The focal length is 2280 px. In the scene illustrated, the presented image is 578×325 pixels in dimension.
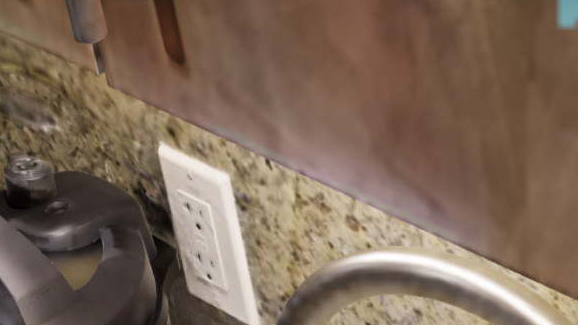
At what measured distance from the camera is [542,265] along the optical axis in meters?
0.66

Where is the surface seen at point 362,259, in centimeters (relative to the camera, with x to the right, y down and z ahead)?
(3.7, 4.8, 113.6)

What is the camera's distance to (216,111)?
769mm

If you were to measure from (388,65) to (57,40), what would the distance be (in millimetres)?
194

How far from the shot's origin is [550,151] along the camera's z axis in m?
0.64

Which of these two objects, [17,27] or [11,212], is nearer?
[17,27]

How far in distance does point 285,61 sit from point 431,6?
0.280 ft

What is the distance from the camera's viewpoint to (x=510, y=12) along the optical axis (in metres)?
0.62

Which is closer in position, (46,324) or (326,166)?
(326,166)

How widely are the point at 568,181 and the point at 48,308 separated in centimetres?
75.7

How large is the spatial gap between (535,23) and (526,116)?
33 millimetres

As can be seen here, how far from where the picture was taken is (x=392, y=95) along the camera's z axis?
0.68m

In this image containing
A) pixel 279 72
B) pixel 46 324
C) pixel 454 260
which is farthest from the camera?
pixel 46 324

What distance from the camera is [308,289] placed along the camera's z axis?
1161 mm

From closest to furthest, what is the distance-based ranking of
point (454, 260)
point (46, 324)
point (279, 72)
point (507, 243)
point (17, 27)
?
point (507, 243) < point (279, 72) < point (17, 27) < point (454, 260) < point (46, 324)

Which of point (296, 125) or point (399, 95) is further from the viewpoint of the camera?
point (296, 125)

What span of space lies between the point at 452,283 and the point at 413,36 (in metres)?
0.46

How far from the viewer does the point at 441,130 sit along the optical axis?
2.203 ft

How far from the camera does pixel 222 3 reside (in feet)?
2.41

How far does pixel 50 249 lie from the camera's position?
142.0 centimetres

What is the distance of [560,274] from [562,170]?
0.04 metres

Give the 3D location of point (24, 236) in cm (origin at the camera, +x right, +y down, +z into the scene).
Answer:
(-15.9, 4.4, 136.9)

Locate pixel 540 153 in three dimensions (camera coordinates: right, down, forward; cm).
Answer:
(7.0, -0.3, 63.9)
